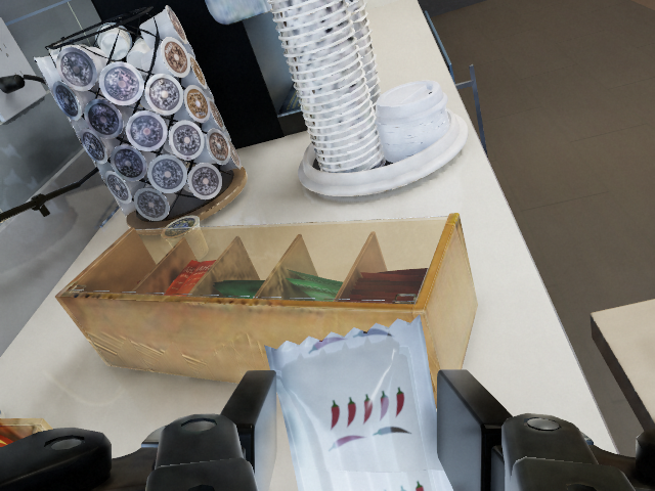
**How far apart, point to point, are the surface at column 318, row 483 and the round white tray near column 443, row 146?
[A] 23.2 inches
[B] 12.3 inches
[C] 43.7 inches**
A

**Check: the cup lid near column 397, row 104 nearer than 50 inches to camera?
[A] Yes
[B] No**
A

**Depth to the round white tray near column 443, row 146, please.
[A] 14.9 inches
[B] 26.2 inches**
B

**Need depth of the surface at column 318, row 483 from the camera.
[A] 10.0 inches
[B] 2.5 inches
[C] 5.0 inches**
C

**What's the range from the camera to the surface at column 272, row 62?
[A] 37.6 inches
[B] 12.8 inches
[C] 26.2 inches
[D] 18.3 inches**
A

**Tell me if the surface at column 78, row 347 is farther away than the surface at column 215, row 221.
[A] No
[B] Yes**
A

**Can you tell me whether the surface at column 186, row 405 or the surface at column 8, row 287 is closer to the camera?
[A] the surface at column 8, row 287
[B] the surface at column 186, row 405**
B

